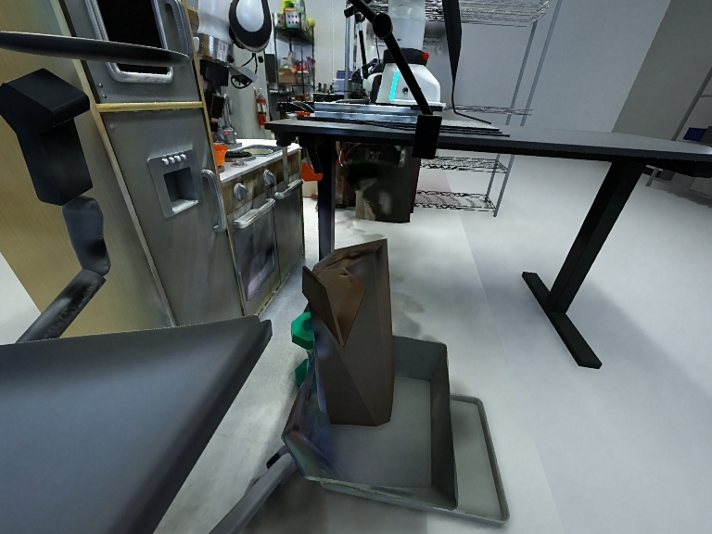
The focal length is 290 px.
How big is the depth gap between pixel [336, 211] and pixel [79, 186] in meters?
1.829 m.

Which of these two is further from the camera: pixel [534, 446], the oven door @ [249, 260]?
The oven door @ [249, 260].

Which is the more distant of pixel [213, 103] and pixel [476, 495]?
Pixel [213, 103].

